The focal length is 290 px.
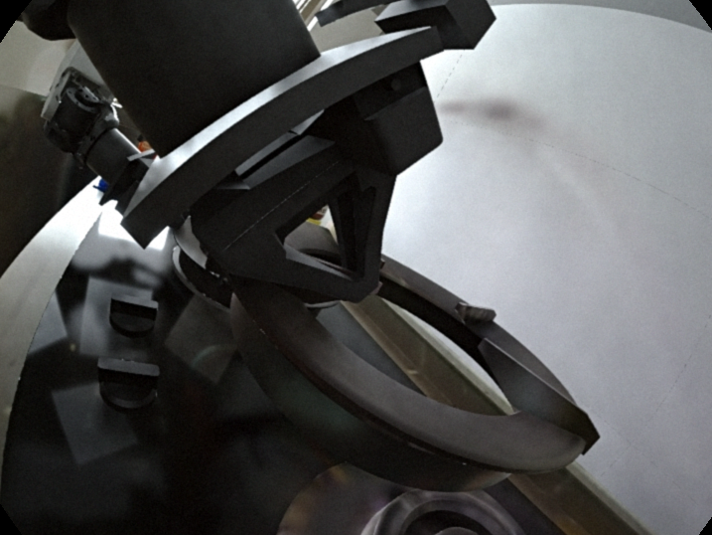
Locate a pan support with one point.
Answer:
(478, 456)

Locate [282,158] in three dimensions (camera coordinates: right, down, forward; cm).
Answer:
(-2.2, -3.2, 8.2)

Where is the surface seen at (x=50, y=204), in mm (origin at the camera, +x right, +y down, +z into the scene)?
(-1007, -214, 577)

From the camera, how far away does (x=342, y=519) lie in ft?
0.45

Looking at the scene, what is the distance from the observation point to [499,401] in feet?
1.09

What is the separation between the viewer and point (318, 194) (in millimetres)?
78

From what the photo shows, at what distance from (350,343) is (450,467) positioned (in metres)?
0.31

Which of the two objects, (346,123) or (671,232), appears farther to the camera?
(671,232)

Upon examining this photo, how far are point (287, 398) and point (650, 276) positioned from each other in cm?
40.2

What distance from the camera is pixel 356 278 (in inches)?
5.10

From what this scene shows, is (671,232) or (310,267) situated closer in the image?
(310,267)

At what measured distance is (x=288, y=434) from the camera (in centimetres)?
19.2

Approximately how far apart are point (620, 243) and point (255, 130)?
0.41 m

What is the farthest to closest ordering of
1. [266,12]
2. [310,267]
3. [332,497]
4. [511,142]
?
1. [511,142]
2. [332,497]
3. [310,267]
4. [266,12]

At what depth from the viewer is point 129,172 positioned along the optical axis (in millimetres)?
254

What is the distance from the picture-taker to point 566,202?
0.33 m

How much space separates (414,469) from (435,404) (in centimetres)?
2.4

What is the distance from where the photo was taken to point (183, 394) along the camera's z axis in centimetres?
17.2
